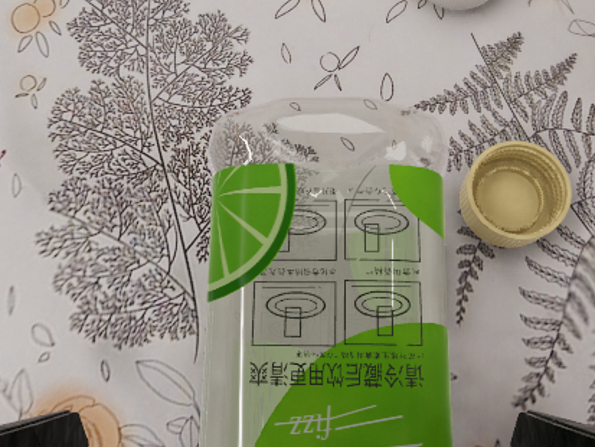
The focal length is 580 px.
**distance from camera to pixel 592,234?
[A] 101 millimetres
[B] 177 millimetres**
[B]

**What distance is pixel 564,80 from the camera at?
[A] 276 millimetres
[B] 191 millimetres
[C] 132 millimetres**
[B]

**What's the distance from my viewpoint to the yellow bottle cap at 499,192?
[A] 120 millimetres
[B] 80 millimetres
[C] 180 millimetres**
[C]

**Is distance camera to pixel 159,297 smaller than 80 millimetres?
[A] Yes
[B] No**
[B]

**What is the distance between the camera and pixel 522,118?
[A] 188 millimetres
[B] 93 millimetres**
[A]

